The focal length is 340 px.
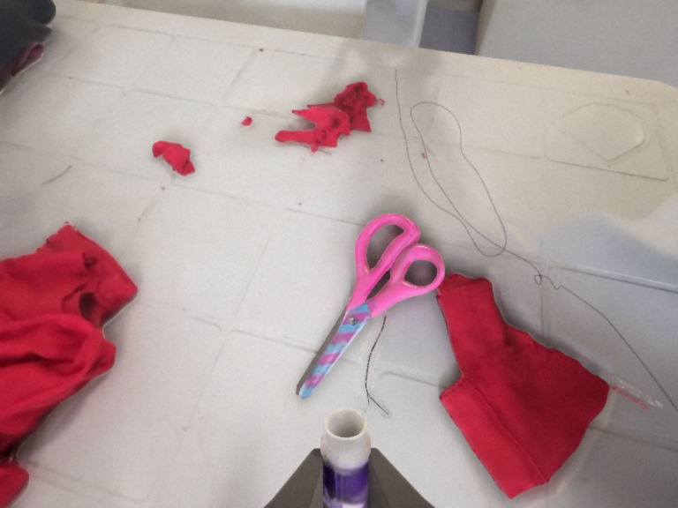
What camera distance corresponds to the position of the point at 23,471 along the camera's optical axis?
167 millimetres

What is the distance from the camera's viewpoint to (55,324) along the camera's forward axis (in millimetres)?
180

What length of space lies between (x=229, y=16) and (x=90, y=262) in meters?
0.57

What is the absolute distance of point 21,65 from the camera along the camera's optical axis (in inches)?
13.16

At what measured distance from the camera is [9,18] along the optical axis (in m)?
0.33

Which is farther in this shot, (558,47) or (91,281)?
(558,47)

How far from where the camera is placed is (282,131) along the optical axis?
11.09 inches

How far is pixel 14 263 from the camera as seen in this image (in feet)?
0.69

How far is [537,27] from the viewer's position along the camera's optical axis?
1.33 m

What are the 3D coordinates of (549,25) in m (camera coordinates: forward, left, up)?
(1.314, -0.824, 0.897)

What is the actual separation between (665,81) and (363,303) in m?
1.90

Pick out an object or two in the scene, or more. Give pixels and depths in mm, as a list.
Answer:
- small red scrap [174,152]: 268 mm
- pink scissors [400,258]: 216 mm

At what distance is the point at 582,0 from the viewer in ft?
4.03

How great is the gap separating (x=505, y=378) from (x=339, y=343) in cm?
9.4

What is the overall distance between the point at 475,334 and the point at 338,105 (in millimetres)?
220

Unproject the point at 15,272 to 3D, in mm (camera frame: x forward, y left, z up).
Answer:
(207, 200, -12)

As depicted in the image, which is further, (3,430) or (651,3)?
(651,3)

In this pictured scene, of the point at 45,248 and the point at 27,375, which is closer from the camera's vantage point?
the point at 27,375
